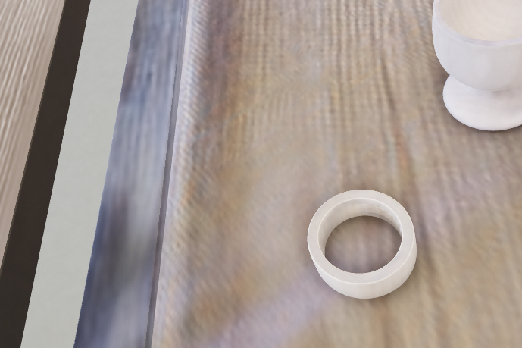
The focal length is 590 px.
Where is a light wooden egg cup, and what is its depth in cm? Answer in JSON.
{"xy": [501, 49], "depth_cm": 21.7}
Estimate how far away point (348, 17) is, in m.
0.329
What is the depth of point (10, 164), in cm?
15.0
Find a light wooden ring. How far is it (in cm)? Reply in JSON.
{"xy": [364, 286], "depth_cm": 22.8}
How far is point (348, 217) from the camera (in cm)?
25.9
